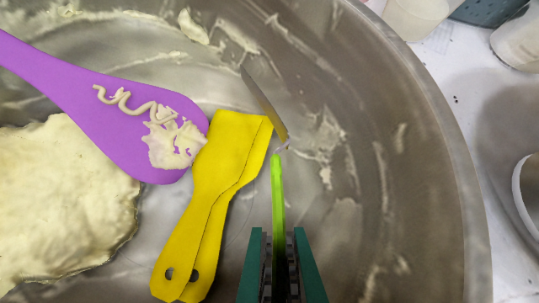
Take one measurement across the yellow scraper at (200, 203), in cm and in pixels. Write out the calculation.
Physical size ~ 17.5 cm
Edge pixels: (159, 298), (241, 113)
Size in the image = sqrt((241 - 159)**2 + (298 - 113)**2) = 202 px
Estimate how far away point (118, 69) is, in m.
0.224
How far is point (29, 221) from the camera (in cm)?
15.9
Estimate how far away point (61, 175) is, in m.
0.179
